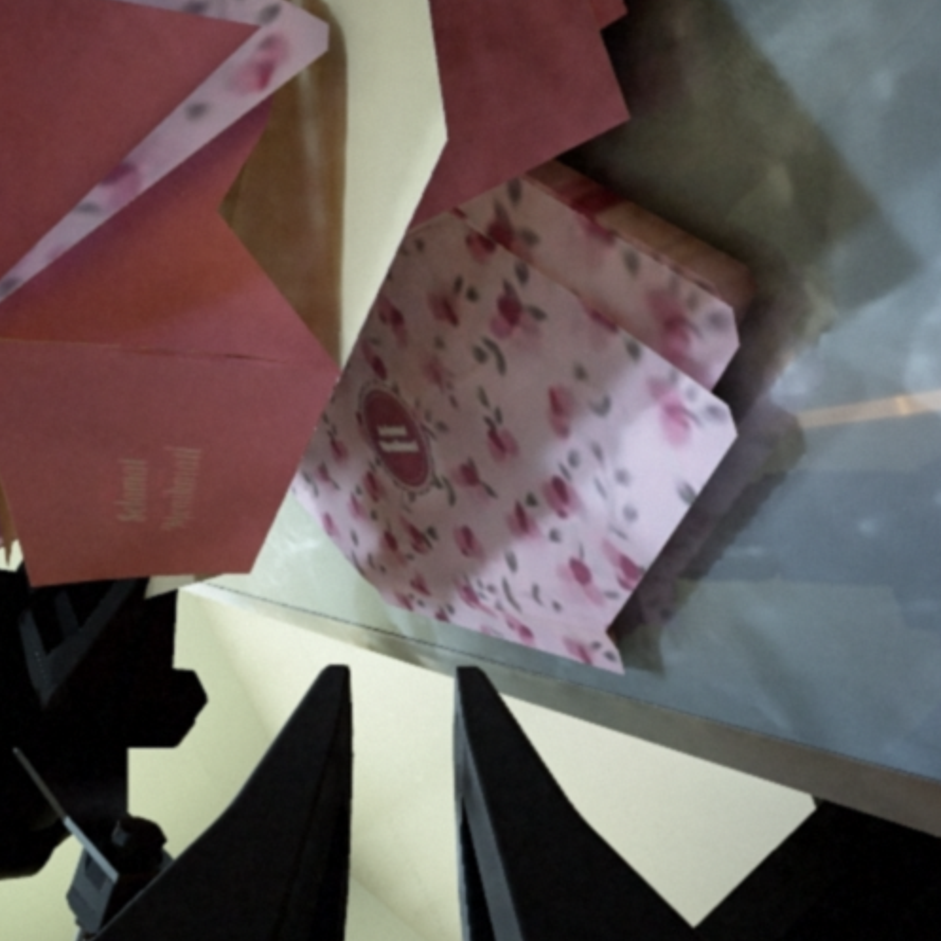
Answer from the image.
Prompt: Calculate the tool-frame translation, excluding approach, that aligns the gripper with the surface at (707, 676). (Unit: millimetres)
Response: right 81 millimetres, then down 82 millimetres

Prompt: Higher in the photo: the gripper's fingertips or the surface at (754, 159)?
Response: the surface at (754, 159)

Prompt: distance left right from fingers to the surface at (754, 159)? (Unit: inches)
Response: right 2.4 inches

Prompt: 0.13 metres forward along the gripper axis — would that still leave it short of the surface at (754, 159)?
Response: no

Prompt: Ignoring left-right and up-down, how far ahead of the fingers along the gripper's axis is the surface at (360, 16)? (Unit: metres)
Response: about 0.089 metres

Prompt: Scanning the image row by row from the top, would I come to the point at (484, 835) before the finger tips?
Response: no

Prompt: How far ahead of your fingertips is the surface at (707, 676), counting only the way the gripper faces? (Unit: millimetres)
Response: about 94 millimetres

